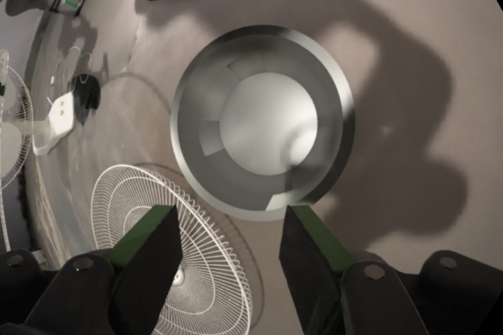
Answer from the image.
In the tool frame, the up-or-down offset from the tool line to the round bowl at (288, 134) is 1.3 inches up.
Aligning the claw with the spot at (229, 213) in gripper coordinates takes 0.3 inches left and 2.3 inches down.
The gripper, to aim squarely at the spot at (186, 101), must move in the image up.
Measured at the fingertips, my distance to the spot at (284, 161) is 7.8 inches.
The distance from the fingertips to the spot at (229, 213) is 6.5 inches.
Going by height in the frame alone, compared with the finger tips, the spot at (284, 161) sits higher.
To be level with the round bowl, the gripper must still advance 7.3 inches.
